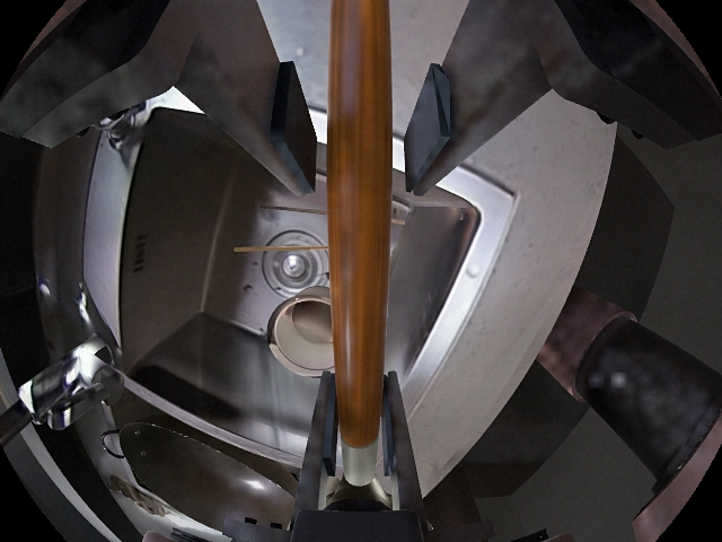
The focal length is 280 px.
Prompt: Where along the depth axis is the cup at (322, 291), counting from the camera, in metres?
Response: It's roughly 0.382m from the lens.

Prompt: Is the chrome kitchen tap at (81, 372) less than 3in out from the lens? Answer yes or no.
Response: no

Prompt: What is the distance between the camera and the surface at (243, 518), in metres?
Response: Roughly 0.366m from the viewpoint.

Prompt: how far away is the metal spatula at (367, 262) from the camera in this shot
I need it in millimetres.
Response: Approximately 85mm.

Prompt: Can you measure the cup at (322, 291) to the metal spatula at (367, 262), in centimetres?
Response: Approximately 30.4cm.

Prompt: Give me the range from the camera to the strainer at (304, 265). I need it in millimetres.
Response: Approximately 416mm.

